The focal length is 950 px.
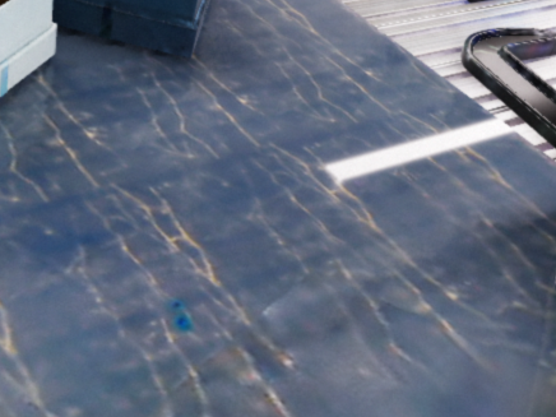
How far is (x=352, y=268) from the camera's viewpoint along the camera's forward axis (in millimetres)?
672

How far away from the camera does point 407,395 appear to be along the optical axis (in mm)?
588

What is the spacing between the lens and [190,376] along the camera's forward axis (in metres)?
0.56

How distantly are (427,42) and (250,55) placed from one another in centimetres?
20.6

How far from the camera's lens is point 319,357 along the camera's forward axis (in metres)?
0.60

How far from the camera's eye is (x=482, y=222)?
2.465ft

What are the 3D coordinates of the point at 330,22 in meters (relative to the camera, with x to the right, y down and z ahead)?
(0.052, -0.186, 0.967)

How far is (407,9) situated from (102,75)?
0.38 m

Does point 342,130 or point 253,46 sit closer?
point 342,130

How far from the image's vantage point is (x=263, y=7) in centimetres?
96.2

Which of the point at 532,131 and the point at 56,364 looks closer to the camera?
the point at 56,364

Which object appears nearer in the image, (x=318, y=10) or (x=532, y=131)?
(x=532, y=131)

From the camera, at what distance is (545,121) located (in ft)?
2.86

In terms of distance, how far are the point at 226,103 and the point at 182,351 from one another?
0.952 ft

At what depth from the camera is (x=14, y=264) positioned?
60.0cm

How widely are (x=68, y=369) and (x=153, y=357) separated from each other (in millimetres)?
52

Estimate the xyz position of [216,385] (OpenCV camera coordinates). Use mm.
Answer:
(-37, 105, 559)

